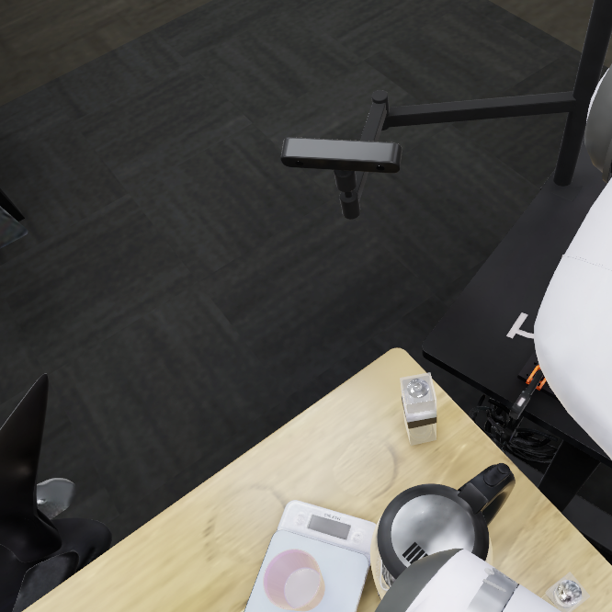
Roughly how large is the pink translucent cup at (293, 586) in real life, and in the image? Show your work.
True size ~ 8.1 cm
Opposite edges: (282, 551), (302, 611)
Size in the image = sqrt((302 - 282)**2 + (611 - 551)**2) = 63 px
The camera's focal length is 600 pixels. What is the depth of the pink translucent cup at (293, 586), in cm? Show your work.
Distance from the camera = focal length * true size / size in the image = 600 * 8.1 / 63 = 77.1 cm
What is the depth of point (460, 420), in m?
0.968
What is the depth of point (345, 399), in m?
1.008
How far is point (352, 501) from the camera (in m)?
0.920
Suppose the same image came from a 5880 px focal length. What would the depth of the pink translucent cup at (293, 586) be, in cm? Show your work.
Distance from the camera = focal length * true size / size in the image = 5880 * 8.1 / 63 = 756.0 cm
